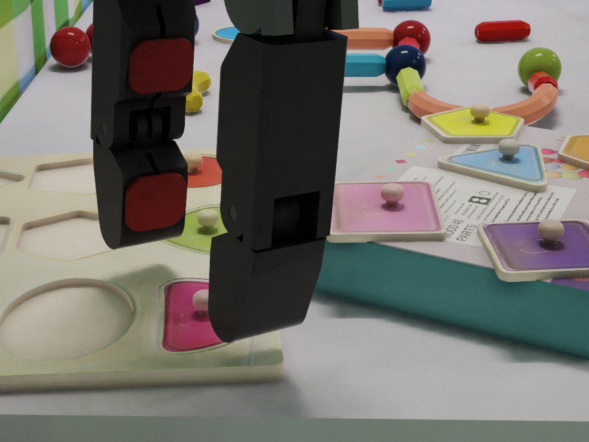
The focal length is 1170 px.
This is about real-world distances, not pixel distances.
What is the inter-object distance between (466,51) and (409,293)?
52.8 centimetres

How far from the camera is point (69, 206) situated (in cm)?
71.3

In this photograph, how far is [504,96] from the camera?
953mm

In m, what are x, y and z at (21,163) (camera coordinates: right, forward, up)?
(-0.184, 0.782, 0.039)

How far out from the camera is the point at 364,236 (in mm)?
600

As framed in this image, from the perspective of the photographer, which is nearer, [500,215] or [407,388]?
[407,388]

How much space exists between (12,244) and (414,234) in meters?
0.231

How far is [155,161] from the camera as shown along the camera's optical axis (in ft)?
1.965

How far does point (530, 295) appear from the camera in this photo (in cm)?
56.7

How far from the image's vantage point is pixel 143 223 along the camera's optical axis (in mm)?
600

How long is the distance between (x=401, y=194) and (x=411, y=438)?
0.155 m

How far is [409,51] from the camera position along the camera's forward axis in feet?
3.126

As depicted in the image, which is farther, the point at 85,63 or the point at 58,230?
the point at 85,63

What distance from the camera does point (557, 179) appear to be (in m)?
0.683

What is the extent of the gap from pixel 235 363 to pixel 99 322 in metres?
0.086

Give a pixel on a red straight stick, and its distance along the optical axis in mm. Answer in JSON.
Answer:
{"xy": [488, 35], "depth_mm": 1101}

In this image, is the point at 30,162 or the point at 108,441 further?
the point at 30,162

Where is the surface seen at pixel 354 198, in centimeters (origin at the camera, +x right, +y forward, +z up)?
(3.3, 64.4, 1.3)
